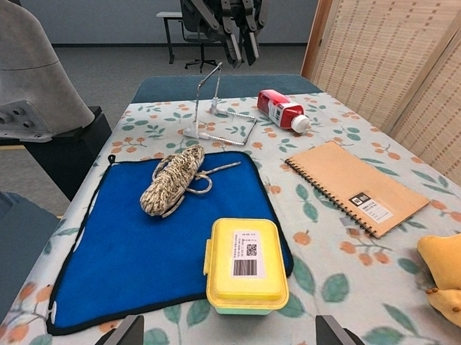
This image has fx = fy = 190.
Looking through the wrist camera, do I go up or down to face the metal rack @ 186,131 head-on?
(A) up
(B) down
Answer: (A)
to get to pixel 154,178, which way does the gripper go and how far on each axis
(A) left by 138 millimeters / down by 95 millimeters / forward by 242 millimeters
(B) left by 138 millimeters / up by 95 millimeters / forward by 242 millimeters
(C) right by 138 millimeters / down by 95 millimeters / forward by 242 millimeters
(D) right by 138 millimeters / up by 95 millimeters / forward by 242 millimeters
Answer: (B)
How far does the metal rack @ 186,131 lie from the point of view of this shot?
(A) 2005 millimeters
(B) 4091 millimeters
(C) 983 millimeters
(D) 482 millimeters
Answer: (D)
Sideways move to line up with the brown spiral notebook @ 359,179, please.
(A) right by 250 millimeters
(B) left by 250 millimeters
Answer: (A)
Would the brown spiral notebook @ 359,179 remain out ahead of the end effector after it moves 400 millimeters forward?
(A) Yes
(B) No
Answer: (B)
